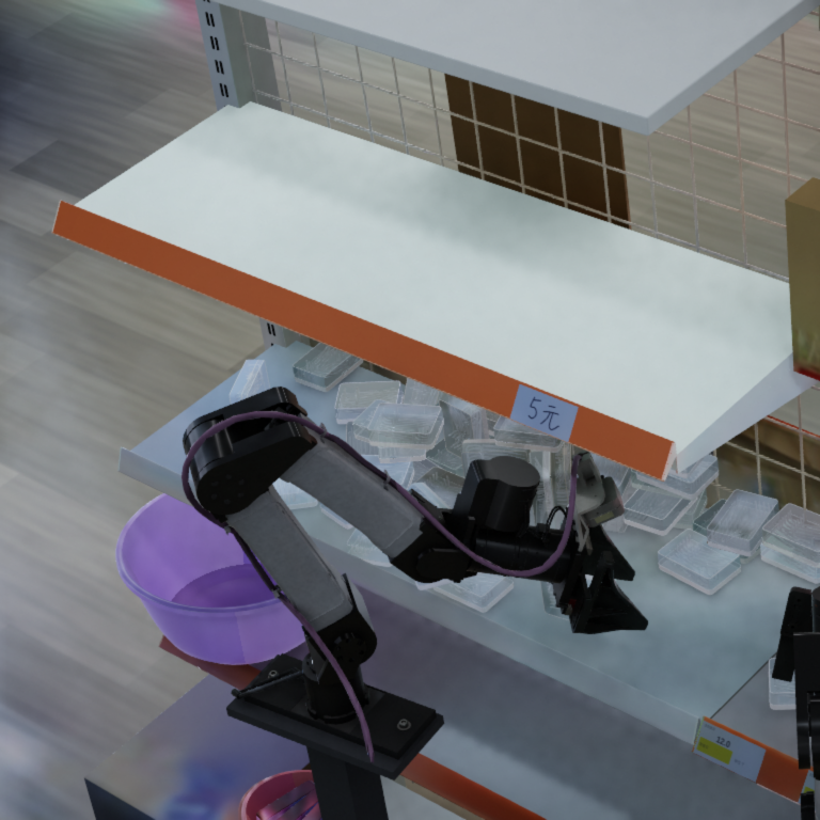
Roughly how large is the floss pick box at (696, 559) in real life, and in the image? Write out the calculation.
Physical size ≈ 8.5 cm
Edges: (666, 544), (731, 578)
Size in the image = √((731 - 666)² + (578 - 544)²) = 73 px
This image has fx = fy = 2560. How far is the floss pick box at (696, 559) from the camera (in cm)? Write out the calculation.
Depth = focal length · physical size / size in the image = 2560 · 8.5 / 73 = 298.1 cm
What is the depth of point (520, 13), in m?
2.474
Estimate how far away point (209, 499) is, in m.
2.543
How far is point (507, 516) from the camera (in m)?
2.663
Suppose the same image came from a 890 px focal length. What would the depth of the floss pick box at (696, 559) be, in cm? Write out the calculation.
Depth = focal length · physical size / size in the image = 890 · 8.5 / 73 = 103.6 cm
